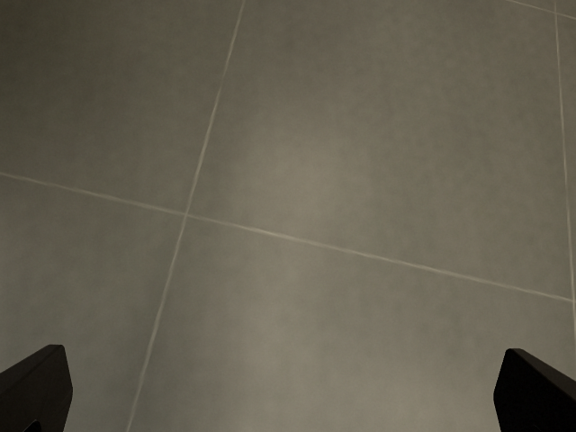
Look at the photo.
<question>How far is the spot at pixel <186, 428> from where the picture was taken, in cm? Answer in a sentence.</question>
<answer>In this image, the depth of the spot at pixel <186, 428> is roughly 65.5 cm.</answer>
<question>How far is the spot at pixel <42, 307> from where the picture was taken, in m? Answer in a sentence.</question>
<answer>In camera coordinates, the spot at pixel <42, 307> has a depth of 0.681 m.</answer>
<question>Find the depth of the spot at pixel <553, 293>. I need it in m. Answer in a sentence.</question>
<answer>The spot at pixel <553, 293> sits 0.818 m from the camera.</answer>
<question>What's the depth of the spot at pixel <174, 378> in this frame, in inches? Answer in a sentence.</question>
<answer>The estimated depth of the spot at pixel <174, 378> from the camera is 26.6 in.</answer>
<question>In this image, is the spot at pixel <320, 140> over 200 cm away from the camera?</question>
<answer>No.</answer>
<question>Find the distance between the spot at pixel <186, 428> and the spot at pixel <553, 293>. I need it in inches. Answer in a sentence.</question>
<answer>Measured in 3D, the distance from the spot at pixel <186, 428> to the spot at pixel <553, 293> is 22.3 in.</answer>
